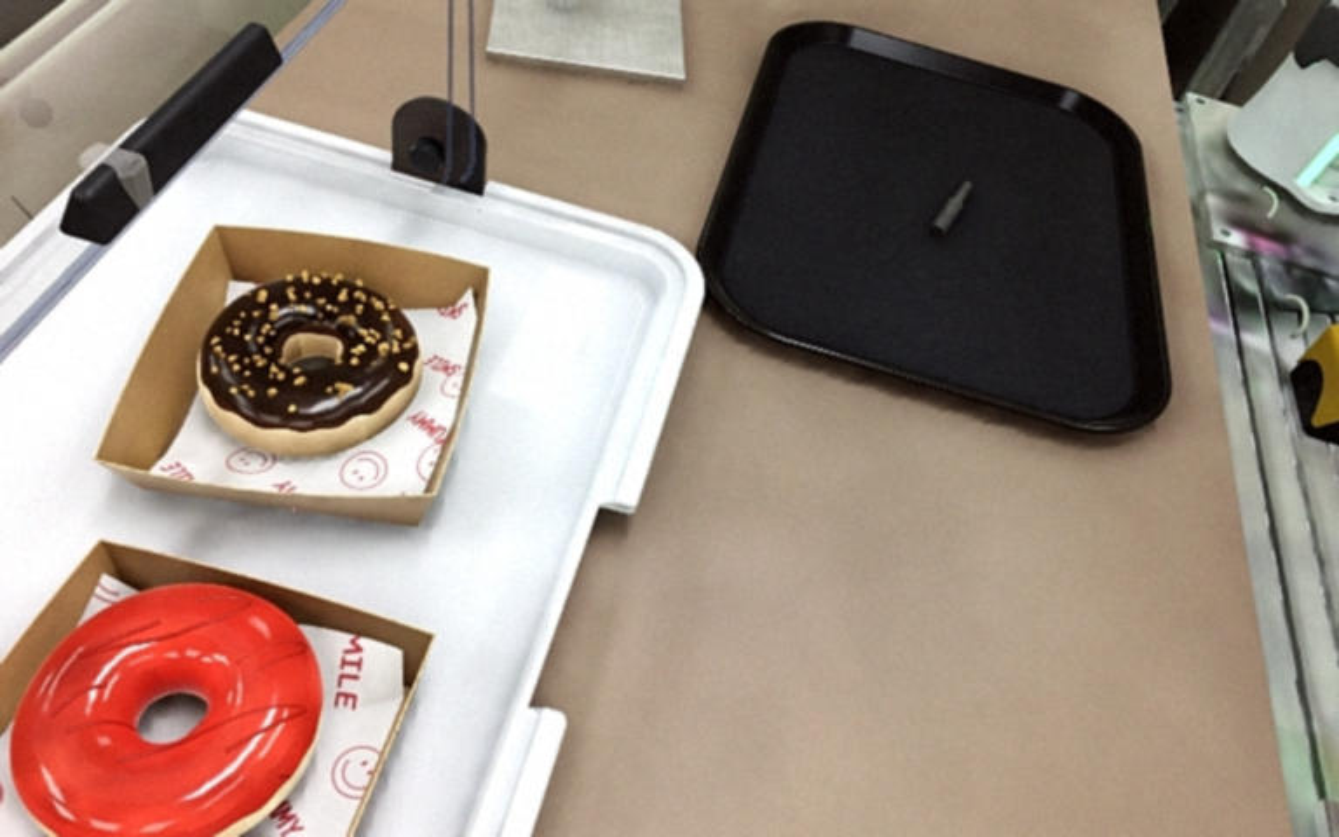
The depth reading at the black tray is 62.7 centimetres.
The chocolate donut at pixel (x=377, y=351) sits 45.8 centimetres from the camera.
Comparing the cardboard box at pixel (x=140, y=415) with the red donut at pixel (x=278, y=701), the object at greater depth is the cardboard box.
